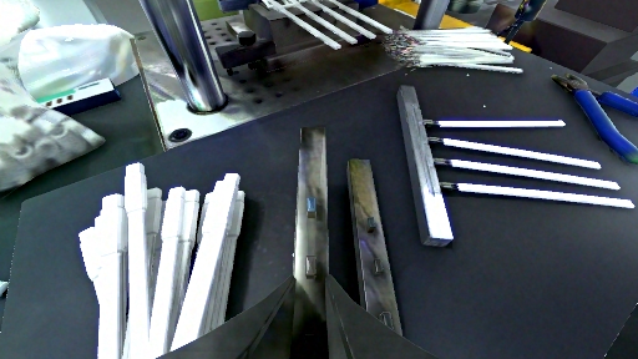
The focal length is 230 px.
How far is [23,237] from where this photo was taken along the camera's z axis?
0.167 m

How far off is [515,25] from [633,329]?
0.407 m

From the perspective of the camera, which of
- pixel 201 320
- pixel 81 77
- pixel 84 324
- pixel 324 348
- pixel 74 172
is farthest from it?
pixel 81 77

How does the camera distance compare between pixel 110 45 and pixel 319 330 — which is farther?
pixel 110 45

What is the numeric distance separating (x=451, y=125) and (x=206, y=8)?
914 mm

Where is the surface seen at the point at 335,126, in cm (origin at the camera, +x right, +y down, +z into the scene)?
(1.8, -5.7, 24.8)

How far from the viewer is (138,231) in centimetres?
13.9

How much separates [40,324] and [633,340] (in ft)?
1.729

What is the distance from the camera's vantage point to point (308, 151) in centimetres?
13.7

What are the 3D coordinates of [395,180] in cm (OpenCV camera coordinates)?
(6.8, 0.1, 20.5)

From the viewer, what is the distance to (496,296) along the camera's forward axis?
0.487ft

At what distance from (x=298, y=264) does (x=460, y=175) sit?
0.178 m

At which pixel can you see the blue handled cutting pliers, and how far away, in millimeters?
(580, 92), 276 millimeters

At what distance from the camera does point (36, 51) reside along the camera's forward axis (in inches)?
13.26

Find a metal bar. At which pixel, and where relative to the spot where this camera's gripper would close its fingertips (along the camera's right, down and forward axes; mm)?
[314,319], offset (3, 8, -16)

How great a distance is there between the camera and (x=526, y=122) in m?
0.248

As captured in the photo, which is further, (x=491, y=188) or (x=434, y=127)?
(x=434, y=127)

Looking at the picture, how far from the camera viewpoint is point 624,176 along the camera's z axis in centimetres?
21.2

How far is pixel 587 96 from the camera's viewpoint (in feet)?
0.880
